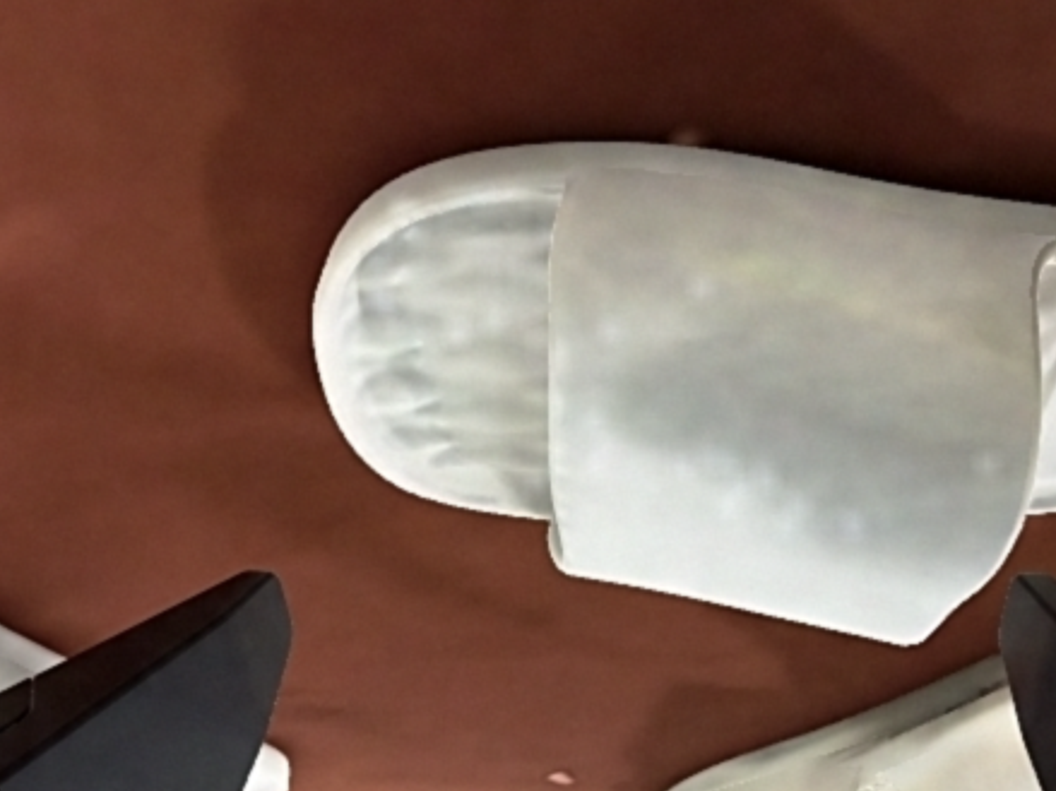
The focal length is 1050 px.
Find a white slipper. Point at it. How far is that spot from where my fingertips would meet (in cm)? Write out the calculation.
Where the fingertips would meet: pixel (642, 602), depth ≈ 11.9 cm
White slipper: pixel (770, 378), depth ≈ 14.5 cm
Forward = object depth − fingertip depth = 14.5 − 11.9 = 2.6 cm
Right of the fingertips ≈ 1.7 cm
Down from the fingertips ≈ -2.6 cm
Total distance = √(forward² + right² + down²) = √(2.6² + 1.7² + (-2.6)²) = 4.1 cm
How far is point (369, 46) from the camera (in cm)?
15.1
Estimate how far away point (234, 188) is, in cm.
16.9
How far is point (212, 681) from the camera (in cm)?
9.9
